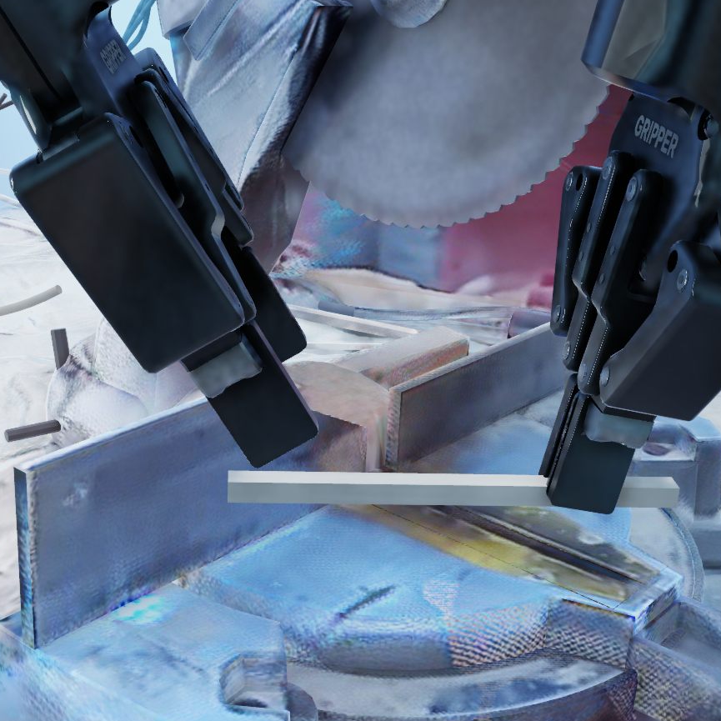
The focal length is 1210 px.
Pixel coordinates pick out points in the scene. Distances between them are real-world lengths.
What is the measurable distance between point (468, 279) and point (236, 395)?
853 millimetres

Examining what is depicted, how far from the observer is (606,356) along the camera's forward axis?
1.156 ft

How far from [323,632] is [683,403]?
25.3 cm

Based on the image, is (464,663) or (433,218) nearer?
(464,663)

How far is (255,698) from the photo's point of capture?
493 millimetres

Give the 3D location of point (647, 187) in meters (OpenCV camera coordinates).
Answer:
(0.079, -0.048, 0.333)

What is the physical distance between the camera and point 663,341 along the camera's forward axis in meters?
0.311

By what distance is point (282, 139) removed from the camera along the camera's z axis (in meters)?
0.629

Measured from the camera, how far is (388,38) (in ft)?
1.886

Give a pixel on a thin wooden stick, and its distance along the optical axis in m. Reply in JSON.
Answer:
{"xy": [508, 489], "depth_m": 0.379}

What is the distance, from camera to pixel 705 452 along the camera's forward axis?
2.409 feet

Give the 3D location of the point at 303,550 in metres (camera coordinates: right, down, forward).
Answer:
(-0.027, 0.091, 0.580)

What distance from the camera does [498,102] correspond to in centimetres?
54.3

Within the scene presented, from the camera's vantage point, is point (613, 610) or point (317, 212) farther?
point (317, 212)

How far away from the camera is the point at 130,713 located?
46.5 centimetres

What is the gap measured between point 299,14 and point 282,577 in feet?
0.866

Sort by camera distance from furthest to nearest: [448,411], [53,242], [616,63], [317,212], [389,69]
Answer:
[317,212], [448,411], [389,69], [616,63], [53,242]

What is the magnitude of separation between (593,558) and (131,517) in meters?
0.224
